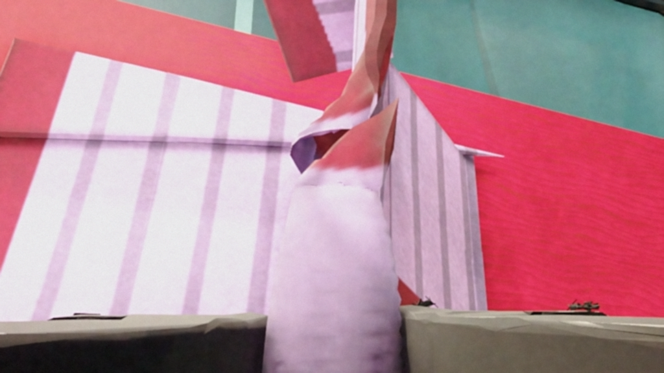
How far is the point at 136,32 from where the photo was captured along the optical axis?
0.396m

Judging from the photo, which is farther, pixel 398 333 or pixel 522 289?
pixel 522 289

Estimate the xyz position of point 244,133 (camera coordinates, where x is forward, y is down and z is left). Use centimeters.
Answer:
(36.6, -2.5, 4.1)

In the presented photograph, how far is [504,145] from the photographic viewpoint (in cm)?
43.1

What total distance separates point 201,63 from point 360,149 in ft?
1.038

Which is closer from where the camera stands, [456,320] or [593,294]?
[456,320]

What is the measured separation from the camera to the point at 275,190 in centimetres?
35.6

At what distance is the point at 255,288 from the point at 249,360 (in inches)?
10.07

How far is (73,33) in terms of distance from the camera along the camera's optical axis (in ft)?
1.255

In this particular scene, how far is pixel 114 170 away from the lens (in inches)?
13.23

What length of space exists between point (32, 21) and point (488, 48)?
0.362 meters

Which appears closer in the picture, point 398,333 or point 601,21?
point 398,333

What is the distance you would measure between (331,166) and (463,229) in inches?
11.11

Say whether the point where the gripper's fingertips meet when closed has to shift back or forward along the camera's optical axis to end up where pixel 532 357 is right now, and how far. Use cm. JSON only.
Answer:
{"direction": "back", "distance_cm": 5.6}

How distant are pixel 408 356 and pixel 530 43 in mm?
607

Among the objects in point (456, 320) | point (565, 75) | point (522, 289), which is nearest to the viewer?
point (456, 320)

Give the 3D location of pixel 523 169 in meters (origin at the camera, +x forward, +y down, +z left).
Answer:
(0.423, -0.009, -0.103)

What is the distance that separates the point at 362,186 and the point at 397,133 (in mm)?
247

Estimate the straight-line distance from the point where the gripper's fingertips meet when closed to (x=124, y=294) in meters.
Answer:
0.233

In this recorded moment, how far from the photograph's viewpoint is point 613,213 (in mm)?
425

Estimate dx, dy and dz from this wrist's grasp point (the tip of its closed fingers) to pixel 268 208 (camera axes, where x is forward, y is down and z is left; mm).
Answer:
(263, -7, 28)

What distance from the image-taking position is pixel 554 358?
0.027 meters

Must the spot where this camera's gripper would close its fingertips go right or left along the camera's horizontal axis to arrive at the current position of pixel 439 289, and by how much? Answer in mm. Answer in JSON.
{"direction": "right", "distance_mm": 43}

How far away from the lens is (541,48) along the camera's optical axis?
2.110 ft

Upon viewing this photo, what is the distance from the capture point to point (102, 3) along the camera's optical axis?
1.315 feet

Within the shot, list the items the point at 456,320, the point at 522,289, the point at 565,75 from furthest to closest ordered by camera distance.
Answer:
the point at 565,75, the point at 522,289, the point at 456,320

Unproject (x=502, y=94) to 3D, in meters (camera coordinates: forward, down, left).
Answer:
(0.592, -0.069, -0.128)
